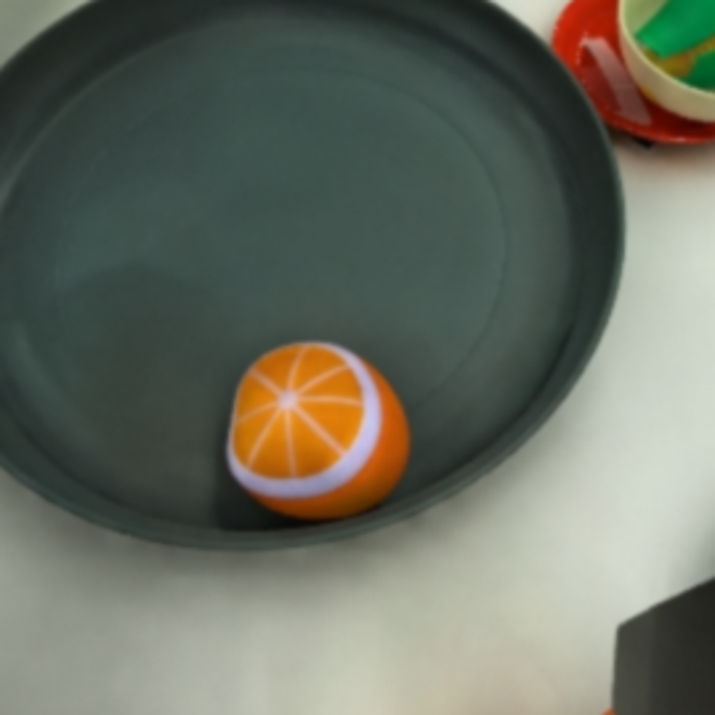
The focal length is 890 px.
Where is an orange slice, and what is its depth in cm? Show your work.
Position in the image: (325, 418)
Opposite edges: (229, 430), (409, 430)
Apparent span = 409 - 229 = 180 px
Physical span ≈ 5.5 cm
Distance from the camera = focal length · physical span / apparent span = 890 · 5.5 / 180 = 27.2 cm
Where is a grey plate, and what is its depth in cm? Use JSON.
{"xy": [219, 195], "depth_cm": 35.4}
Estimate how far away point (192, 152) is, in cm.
36.5
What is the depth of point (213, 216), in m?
0.350
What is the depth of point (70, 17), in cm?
36.1
